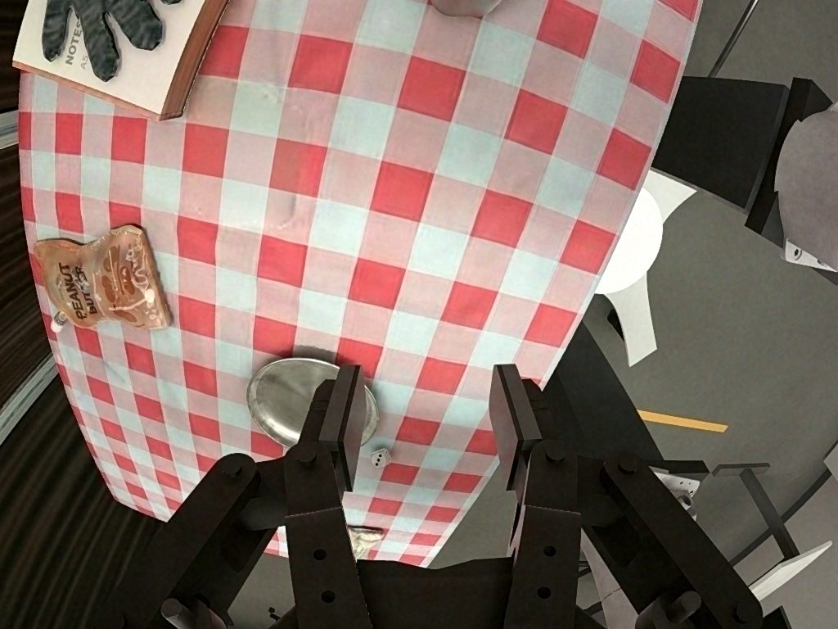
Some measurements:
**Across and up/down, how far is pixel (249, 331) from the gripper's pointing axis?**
163 millimeters left / 98 millimeters down

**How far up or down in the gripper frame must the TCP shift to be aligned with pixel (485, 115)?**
86 millimeters up

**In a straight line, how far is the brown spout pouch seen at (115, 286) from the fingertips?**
344 millimeters

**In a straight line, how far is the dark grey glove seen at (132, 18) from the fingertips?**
310 millimeters

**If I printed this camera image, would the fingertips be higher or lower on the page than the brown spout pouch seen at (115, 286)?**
lower

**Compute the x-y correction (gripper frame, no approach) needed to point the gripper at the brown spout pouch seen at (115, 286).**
291 millimeters left / 36 millimeters down

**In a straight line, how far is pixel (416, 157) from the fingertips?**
207 millimeters

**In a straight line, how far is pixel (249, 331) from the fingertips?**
278 millimeters

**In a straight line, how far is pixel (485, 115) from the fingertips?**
222 millimeters

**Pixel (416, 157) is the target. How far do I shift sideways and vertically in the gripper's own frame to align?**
5 millimeters left / 54 millimeters up

